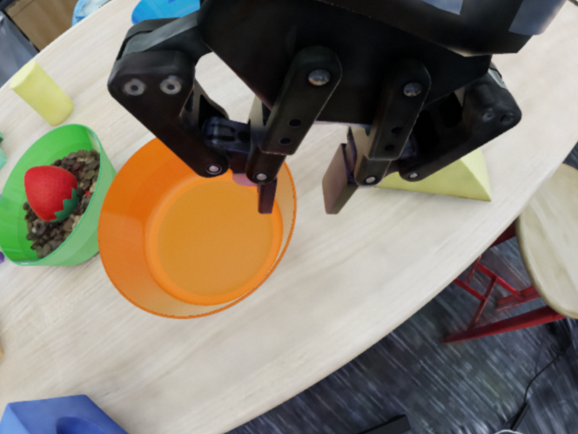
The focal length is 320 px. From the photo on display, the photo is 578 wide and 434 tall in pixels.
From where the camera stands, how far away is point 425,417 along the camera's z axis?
0.944 metres

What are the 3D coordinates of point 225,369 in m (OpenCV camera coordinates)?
(-0.037, 0.094, 0.178)

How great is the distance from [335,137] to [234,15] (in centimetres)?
17.9

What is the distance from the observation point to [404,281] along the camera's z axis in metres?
0.189

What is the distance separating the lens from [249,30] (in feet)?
0.212

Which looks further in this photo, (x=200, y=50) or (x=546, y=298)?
(x=546, y=298)

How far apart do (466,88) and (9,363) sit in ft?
1.202

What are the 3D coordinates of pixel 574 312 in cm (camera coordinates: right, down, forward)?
(56.2, 16.4, 42.6)

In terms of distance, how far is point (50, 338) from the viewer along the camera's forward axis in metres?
0.191

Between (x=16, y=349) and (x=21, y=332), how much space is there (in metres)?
0.018

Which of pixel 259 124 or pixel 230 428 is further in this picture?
pixel 230 428

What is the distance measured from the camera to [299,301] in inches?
7.51

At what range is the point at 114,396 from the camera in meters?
0.173

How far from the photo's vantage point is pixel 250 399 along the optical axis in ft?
0.557

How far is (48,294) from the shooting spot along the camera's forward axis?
206 millimetres

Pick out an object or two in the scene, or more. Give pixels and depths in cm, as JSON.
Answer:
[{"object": "yellow cylinder block", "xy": [37, 93], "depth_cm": 23.3}, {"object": "stool", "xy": [571, 241], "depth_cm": 47.5}, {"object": "green bowl", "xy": [9, 225], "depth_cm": 19.1}]

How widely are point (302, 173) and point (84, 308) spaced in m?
0.193

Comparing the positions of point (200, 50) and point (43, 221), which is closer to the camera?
point (200, 50)
